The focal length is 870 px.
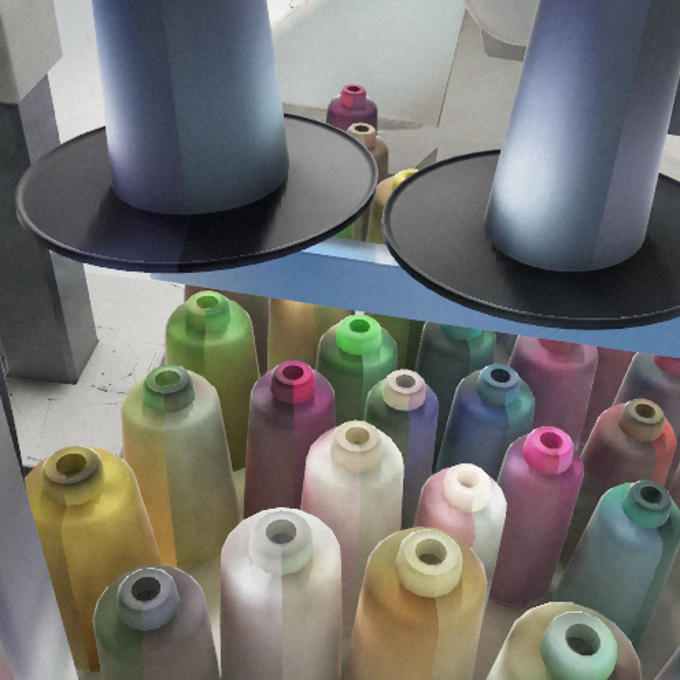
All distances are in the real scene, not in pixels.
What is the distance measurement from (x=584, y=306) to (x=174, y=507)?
0.304 meters

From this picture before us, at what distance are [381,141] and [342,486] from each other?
40.1 cm

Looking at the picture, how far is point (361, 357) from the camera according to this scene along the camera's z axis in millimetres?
547

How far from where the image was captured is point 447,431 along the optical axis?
54.4 cm

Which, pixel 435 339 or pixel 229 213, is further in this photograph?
pixel 435 339

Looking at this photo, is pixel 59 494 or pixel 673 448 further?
pixel 673 448

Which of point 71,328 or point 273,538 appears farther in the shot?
point 71,328

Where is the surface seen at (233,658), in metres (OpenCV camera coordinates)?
(-0.055, 0.165, 0.448)

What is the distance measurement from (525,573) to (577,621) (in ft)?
0.417

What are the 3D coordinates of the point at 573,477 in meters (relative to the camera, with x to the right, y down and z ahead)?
(0.129, 0.076, 0.473)

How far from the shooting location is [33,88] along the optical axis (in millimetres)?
1225

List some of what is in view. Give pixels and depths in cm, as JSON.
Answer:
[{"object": "thread cone", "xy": [643, 7], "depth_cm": 26.4}, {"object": "thread spool", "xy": [288, 666], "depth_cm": 43.6}]

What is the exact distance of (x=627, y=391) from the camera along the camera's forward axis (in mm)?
552

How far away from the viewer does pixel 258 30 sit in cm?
30.9

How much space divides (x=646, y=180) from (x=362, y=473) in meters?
0.218

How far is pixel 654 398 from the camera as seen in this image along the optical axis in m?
0.534

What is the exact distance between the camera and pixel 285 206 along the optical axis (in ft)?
1.107

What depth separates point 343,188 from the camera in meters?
0.349
